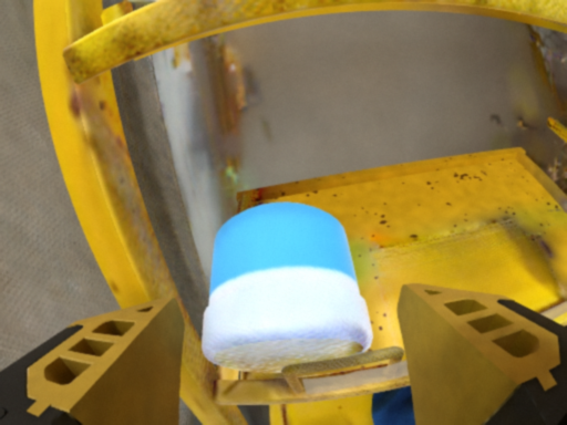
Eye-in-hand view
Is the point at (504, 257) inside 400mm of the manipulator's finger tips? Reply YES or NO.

YES

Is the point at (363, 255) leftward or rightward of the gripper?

Right

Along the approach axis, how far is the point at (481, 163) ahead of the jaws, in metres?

0.157m

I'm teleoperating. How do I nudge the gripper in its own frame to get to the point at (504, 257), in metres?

Right by 0.148m; down by 0.027m; forward by 0.051m

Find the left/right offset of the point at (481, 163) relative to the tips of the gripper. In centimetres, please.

Right by 19.3cm

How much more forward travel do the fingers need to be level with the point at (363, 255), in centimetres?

8.2cm

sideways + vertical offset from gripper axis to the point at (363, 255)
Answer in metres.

Right by 0.052m; down by 0.039m

